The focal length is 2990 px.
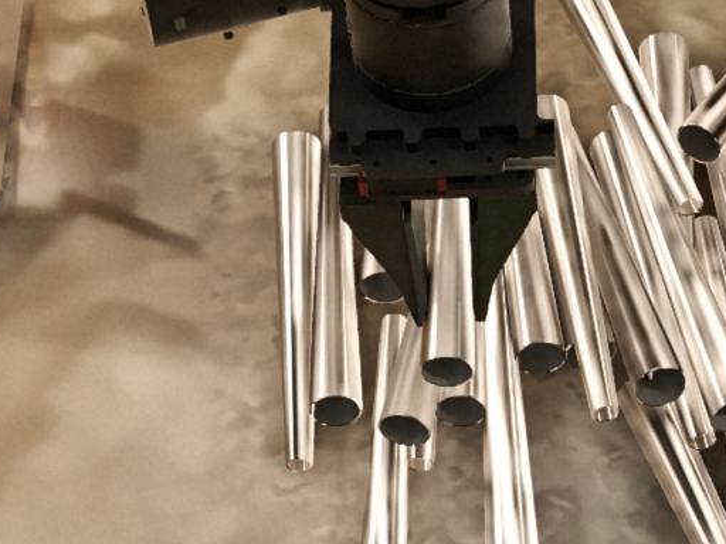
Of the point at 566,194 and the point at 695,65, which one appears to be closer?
the point at 566,194

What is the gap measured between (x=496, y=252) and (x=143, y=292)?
0.611ft

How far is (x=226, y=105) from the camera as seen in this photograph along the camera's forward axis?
4.180 feet

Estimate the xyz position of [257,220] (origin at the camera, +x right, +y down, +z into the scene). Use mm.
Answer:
(-44, -21, 1233)

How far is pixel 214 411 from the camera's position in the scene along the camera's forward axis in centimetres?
117.6

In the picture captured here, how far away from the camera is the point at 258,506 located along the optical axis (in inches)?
45.14

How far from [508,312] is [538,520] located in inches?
3.64

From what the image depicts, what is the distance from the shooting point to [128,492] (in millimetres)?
1156

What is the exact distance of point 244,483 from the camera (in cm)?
115.4

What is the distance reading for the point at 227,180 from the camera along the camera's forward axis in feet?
4.092

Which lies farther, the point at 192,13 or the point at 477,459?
the point at 477,459

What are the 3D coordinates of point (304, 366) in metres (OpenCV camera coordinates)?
(-0.023, 0.037, 1.170)

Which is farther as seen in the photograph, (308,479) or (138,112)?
(138,112)

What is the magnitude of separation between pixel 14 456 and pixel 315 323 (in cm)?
12.9

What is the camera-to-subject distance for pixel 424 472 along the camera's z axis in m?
1.149

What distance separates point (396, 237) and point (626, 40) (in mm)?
211

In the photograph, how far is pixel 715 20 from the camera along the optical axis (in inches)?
50.43
